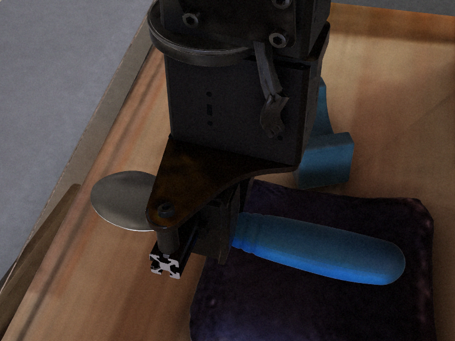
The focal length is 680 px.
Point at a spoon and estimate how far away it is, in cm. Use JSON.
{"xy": [256, 228], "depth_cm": 27.7}
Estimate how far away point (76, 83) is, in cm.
132.4
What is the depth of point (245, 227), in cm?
27.8
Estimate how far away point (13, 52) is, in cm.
139.6
